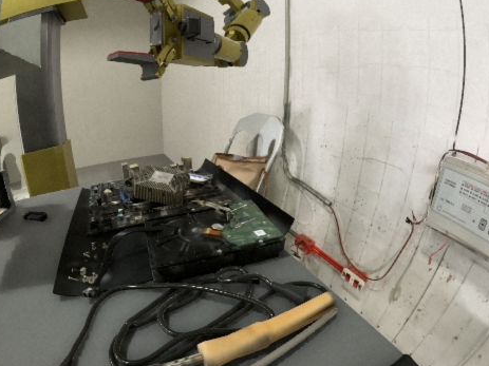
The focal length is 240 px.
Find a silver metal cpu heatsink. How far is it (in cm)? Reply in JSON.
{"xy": [163, 187], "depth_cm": 32.7}
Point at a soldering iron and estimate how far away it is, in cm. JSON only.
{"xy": [317, 309], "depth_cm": 17.0}
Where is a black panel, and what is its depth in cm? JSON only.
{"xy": [77, 235], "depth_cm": 28.8}
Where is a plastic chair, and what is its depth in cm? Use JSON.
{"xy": [255, 122], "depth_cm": 124.2}
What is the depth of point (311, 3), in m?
0.746
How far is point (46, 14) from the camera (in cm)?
37.7
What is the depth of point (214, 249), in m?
0.242
